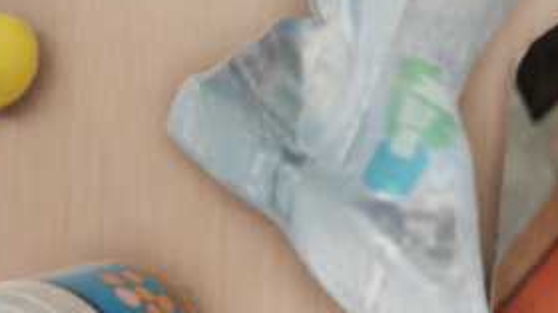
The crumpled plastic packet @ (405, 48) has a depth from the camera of 26.2 centimeters.
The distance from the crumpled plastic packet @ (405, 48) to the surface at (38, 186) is 15.4 centimeters.
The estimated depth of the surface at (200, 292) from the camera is 32.0 centimeters.
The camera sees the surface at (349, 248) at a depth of 26.7 centimeters.
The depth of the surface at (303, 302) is 30.8 centimeters.
